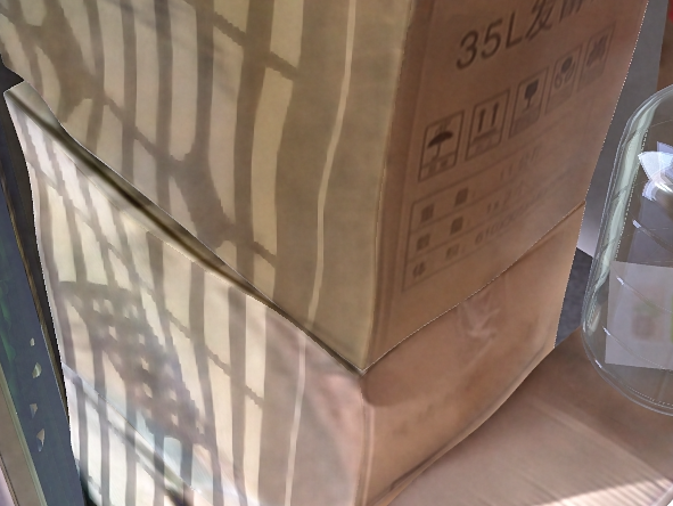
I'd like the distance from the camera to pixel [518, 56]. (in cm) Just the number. 79.8
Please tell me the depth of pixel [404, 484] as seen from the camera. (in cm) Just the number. 106.0
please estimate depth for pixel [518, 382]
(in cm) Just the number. 113.3
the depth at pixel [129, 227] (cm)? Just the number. 107.5
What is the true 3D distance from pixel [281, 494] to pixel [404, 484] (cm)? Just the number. 13.1
